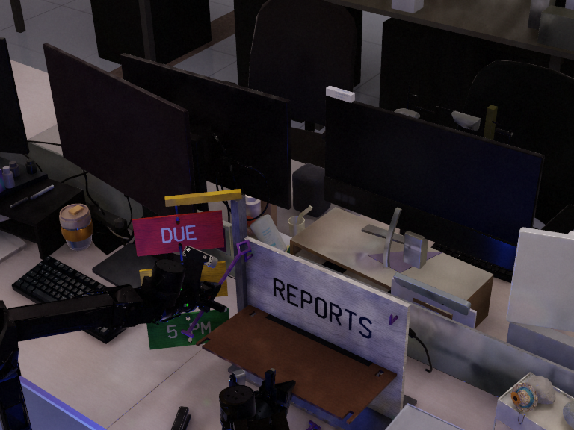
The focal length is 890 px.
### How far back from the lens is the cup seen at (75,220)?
2.43 meters

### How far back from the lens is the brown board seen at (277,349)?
1.92 meters

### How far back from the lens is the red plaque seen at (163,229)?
1.92 meters

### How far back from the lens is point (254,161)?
2.32 meters

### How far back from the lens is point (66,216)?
2.44 meters

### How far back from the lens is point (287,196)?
2.31 meters

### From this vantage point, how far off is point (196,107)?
2.34 meters

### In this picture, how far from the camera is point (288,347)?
1.93 meters

